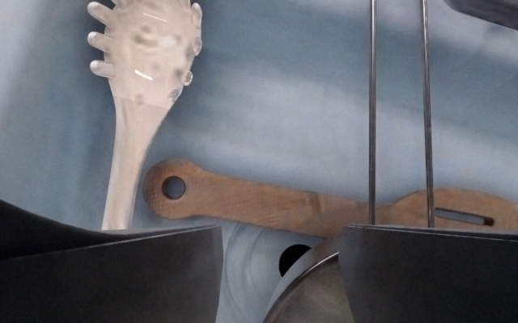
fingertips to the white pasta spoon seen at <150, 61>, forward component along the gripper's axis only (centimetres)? 6.3 centimetres
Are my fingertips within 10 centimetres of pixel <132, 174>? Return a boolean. True
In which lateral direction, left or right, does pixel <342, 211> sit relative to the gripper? Right
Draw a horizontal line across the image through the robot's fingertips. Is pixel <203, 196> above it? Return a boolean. True
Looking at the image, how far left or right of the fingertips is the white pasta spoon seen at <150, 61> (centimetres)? Left 4.5 centimetres
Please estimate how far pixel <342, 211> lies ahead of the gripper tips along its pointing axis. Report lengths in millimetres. 47 millimetres
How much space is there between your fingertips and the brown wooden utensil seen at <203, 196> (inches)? 2.5 inches
